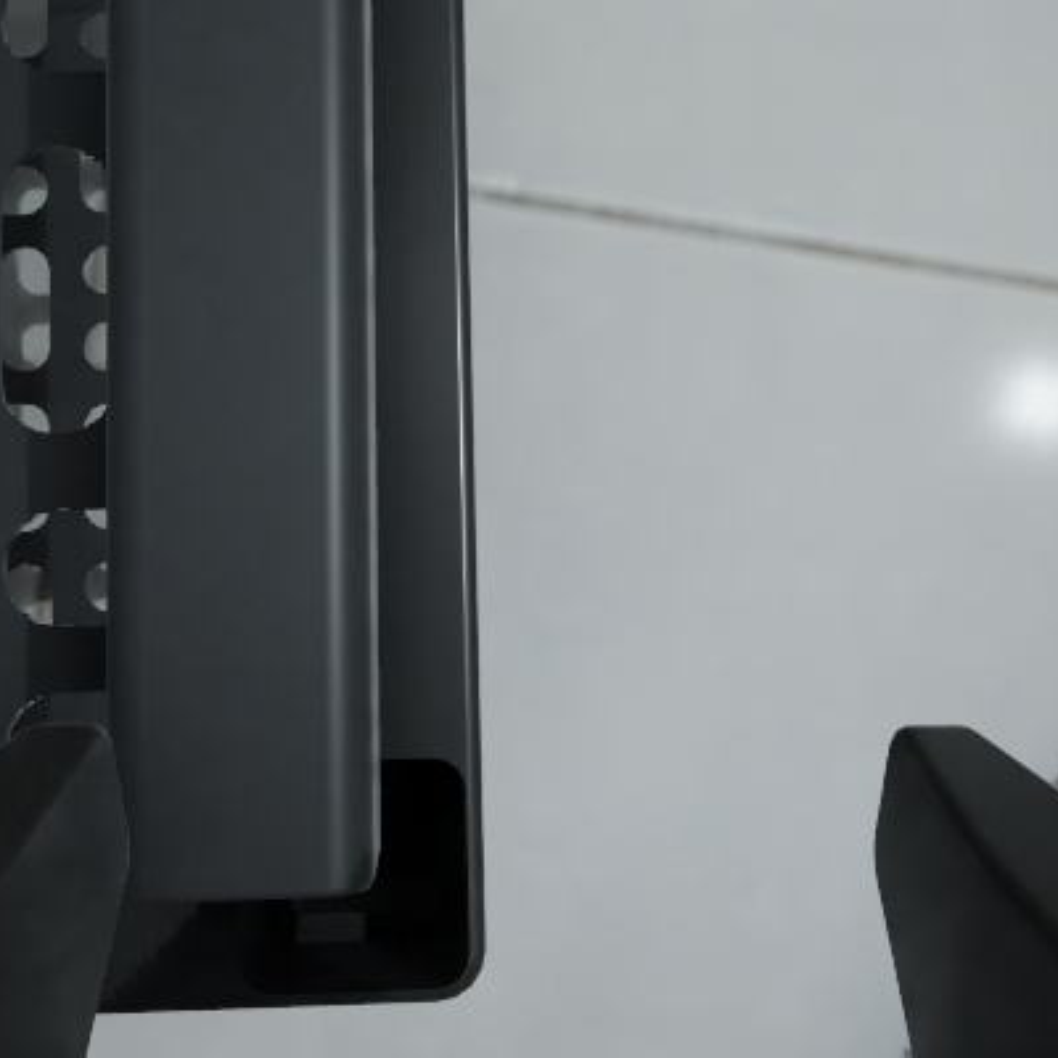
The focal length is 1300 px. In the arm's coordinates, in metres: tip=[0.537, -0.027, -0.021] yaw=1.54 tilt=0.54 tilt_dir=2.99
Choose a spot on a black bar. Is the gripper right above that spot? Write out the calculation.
Black bar: at (239, 747)
Going straight down, the gripper lands at: (472, 714)
Error right in the image ≈ -0.019 m
Error up in the image ≈ -0.001 m
Image right, in the arm's axes = (cos(yaw), sin(yaw)) = (cos(1.54), sin(1.54)) = (0.031, 1.000)
Image up, in the arm's axes = (-sin(yaw), cos(yaw)) = (-1.000, 0.031)
Move = error right × image right + error up × image up = -0.019 × (0.031, 1.000) + (-0.001) × (-1.000, 0.031) = (0.000, -0.019) m
Target = tip + move = (0.537, -0.027) + (0.000, -0.019) = (0.537, -0.046) m
Length of the move = √(0.000² + (-0.019)²) = 0.019 m
Lined up (within 0.02 m)? 0.019 < 0.02, so yes
